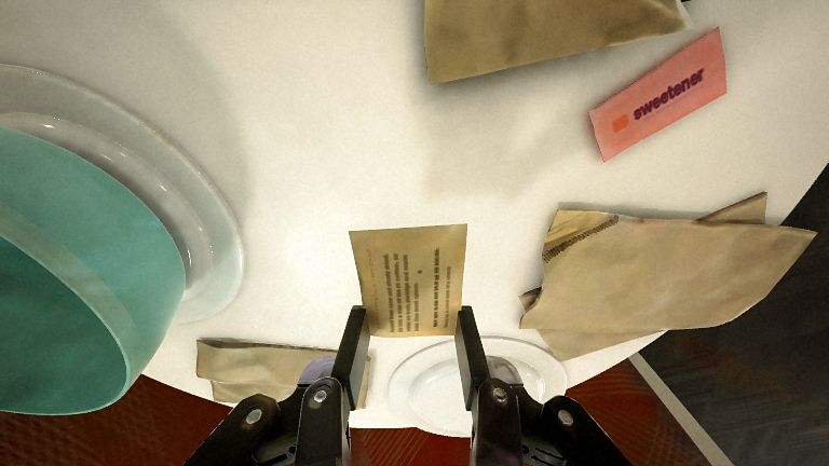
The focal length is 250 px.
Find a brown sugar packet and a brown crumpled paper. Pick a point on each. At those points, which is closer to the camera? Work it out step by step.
Brown sugar packet: pixel (410, 261), depth ≈ 10.1 cm
Brown crumpled paper: pixel (658, 276), depth ≈ 17.7 cm
Compare the depths: 10.1 < 17.7
Closer: brown sugar packet
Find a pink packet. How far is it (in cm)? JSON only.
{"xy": [633, 122], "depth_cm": 13.6}
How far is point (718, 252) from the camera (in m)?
0.17
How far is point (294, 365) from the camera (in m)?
0.24
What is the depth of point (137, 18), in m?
0.12
